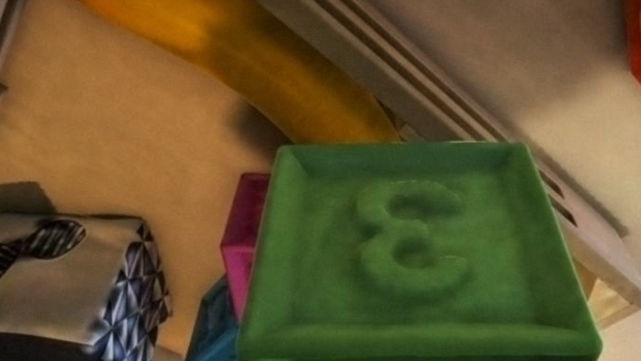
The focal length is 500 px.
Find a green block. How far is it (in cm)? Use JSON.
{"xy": [357, 264], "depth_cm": 8.6}
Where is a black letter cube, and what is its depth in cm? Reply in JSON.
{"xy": [108, 305], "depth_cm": 23.5}
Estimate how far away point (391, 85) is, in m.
0.170
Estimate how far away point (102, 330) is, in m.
0.228
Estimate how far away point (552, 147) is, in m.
0.250
